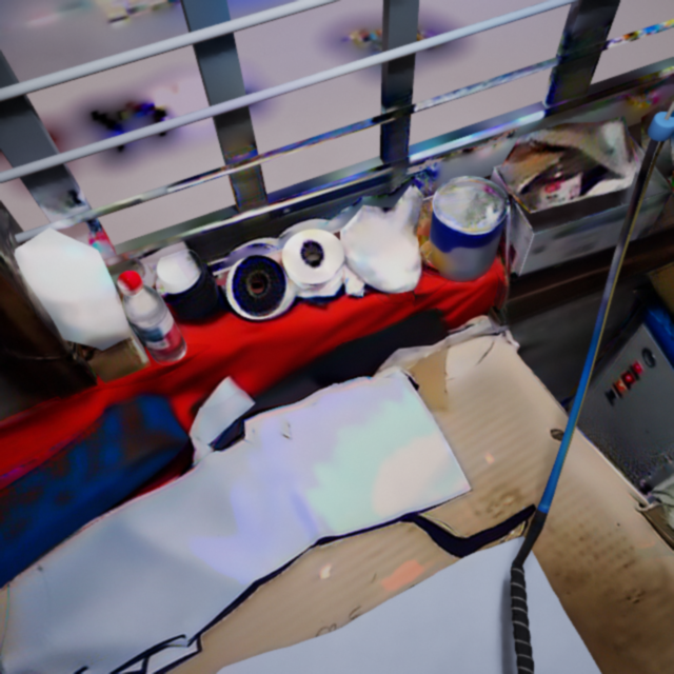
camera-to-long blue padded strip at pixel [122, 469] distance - 42 in
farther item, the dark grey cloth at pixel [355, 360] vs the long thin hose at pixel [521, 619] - The dark grey cloth
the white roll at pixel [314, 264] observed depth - 43 in
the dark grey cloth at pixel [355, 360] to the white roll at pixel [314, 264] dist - 8 in
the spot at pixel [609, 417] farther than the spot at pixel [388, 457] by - 17 in
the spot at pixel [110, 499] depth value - 42 in
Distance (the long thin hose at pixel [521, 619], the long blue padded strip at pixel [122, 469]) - 25 in
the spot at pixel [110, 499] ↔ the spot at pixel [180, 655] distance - 10 in
